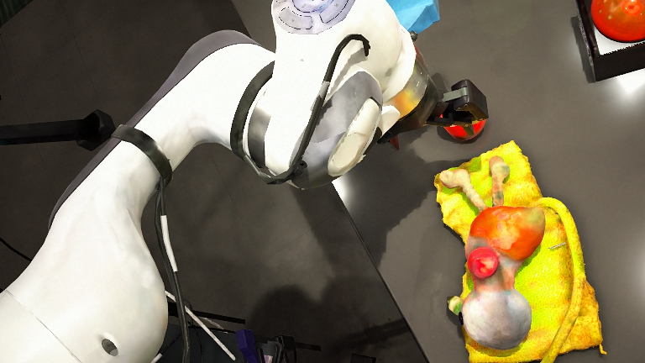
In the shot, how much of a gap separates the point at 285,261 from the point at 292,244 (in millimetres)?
53

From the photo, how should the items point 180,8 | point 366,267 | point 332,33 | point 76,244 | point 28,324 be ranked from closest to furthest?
point 28,324, point 76,244, point 332,33, point 366,267, point 180,8

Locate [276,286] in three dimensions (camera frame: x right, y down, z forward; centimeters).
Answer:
(-13.4, 30.7, 205.9)

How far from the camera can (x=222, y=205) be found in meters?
2.209

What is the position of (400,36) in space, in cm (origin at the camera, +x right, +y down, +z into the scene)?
(6.6, -12.3, 59.7)

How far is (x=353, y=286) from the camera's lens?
6.442ft

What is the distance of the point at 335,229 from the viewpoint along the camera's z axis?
2.031m

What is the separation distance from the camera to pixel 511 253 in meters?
0.828

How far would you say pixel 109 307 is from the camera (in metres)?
0.463

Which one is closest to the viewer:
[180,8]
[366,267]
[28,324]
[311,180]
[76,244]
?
[28,324]

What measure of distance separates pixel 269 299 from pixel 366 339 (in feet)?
1.064

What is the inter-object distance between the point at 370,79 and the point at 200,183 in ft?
5.723

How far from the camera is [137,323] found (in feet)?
1.556

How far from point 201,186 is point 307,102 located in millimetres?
1752

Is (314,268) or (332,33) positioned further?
(314,268)

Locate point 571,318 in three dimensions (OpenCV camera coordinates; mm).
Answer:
(294, 161, 828)

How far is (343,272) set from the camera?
198.5 cm

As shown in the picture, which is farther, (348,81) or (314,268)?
(314,268)

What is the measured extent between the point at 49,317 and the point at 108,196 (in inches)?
4.49

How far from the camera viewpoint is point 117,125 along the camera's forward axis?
2473mm

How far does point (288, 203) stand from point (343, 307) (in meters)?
0.362

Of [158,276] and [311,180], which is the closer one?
[158,276]

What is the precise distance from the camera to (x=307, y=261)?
80.28 inches
